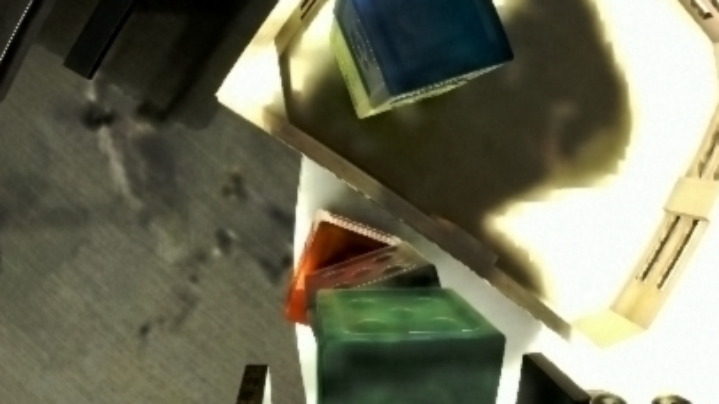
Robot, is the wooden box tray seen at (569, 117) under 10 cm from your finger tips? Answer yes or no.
No

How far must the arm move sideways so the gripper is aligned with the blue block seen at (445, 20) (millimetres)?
Maybe 21 mm to the right.

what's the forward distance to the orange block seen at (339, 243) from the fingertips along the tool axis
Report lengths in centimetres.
Around 8 cm forward.

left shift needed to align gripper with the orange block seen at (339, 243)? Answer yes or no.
Yes

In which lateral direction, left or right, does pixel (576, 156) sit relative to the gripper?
For pixel (576, 156), it's right.

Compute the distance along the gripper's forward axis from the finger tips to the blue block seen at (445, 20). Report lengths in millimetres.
24 mm from the fingertips.

